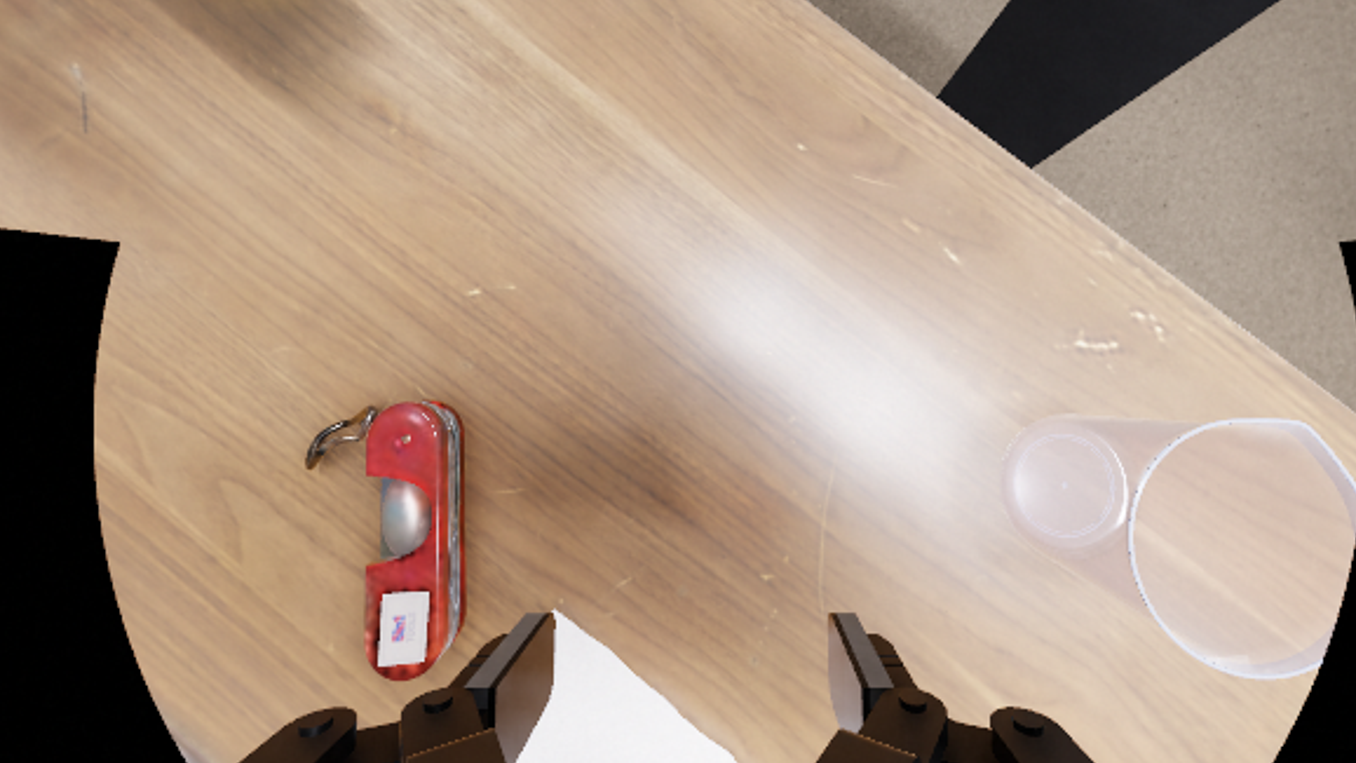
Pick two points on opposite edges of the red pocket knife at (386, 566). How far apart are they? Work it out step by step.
Real span ≈ 10.9 cm
Edge pixels: (384, 411), (388, 678)
Apparent span = √((388 - 384)² + (678 - 411)²) = 267 px
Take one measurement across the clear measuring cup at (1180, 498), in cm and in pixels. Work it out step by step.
Real span ≈ 6.9 cm
Edge pixels: (1177, 642), (1182, 420)
Apparent span = √((1182 - 1177)² + (642 - 420)²) = 222 px
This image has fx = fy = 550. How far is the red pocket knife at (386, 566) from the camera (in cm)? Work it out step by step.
Distance = focal length × real span / apparent span = 550 × 10.9 / 267 = 22.5 cm
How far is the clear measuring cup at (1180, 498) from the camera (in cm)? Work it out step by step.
Distance = focal length × real span / apparent span = 550 × 6.9 / 222 = 17.1 cm
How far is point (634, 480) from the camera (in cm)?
26.3
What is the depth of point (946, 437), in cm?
26.7
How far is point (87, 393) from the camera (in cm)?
1.2
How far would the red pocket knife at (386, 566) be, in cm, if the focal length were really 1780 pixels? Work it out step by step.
Distance = focal length × real span / apparent span = 1780 × 10.9 / 267 = 72.7 cm
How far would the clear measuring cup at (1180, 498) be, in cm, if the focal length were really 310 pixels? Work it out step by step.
Distance = focal length × real span / apparent span = 310 × 6.9 / 222 = 9.6 cm
